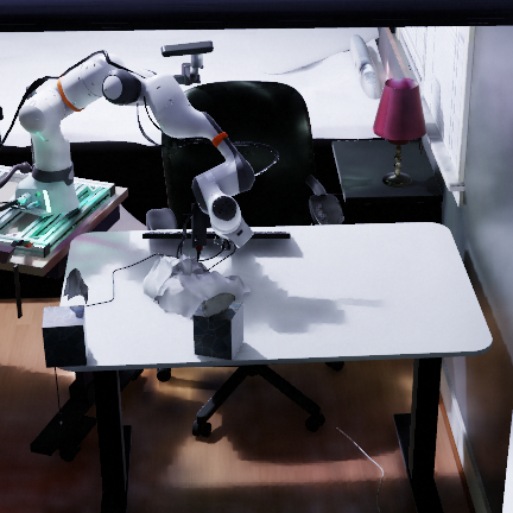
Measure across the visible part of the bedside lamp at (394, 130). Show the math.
Actual size: about 16.9 cm
Opposite edges: (373, 125), (419, 137)
Size in the image = sqrt((419 - 373)^2 + (137 - 125)^2) = 48 px
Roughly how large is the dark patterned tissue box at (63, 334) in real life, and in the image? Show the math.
Actual size: about 15.9 cm
Opposite edges: (62, 306), (66, 366)
Size in the image = sqrt((66 - 62)^2 + (366 - 306)^2) = 60 px
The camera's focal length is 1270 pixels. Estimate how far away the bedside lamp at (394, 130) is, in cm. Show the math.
Depth = focal length * actual size / size in the image = 1270 * 16.9 / 48 = 447.1 cm
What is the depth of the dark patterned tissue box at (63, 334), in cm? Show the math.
Depth = focal length * actual size / size in the image = 1270 * 15.9 / 60 = 336.6 cm
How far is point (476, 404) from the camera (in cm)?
396.3
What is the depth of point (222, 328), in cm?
331.5
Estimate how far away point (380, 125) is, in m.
4.403
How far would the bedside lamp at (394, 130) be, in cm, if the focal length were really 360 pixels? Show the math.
Depth = focal length * actual size / size in the image = 360 * 16.9 / 48 = 126.7 cm
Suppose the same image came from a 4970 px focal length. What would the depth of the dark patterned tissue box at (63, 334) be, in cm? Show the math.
Depth = focal length * actual size / size in the image = 4970 * 15.9 / 60 = 1317.0 cm
